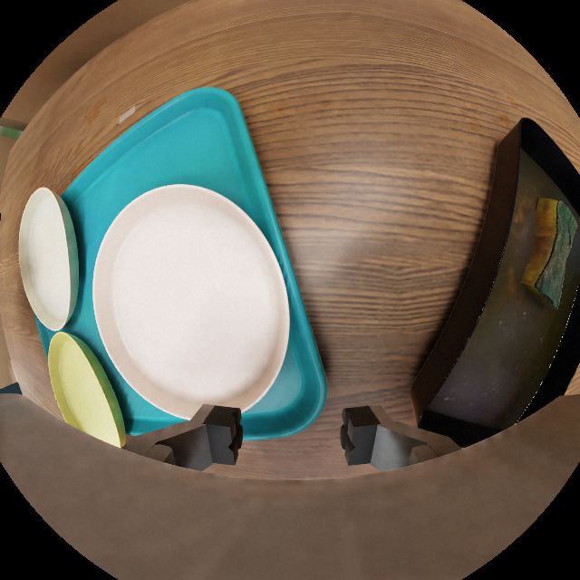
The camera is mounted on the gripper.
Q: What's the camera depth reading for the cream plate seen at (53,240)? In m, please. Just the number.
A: 0.177
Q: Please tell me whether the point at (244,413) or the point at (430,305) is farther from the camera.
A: point at (244,413)
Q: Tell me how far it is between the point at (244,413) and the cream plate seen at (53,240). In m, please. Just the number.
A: 0.307
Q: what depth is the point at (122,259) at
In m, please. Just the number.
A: 0.172
